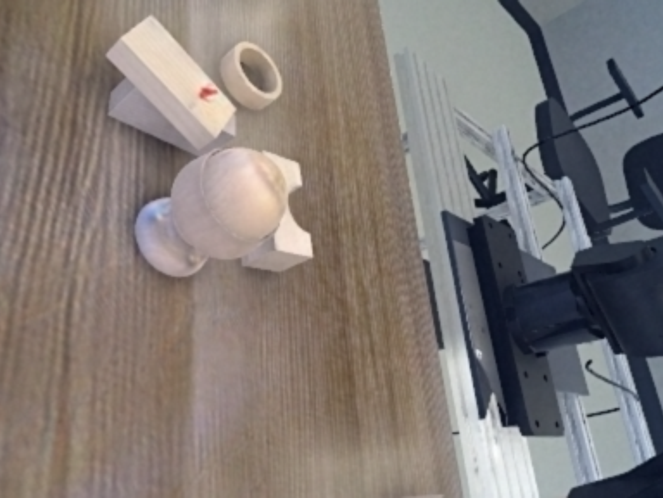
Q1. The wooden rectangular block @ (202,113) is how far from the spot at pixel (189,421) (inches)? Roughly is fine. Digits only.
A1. 6

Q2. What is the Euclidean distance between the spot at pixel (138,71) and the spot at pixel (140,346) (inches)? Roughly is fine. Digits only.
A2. 5

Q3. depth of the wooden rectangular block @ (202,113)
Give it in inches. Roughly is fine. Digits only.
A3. 11

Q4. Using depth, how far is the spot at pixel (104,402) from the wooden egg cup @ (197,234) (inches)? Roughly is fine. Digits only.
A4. 3

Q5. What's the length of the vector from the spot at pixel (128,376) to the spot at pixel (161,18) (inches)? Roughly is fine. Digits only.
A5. 9

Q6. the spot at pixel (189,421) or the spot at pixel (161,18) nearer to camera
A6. spot at pixel (189,421)

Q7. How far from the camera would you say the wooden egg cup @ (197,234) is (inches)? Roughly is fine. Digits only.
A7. 10

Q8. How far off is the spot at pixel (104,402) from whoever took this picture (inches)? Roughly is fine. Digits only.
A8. 9

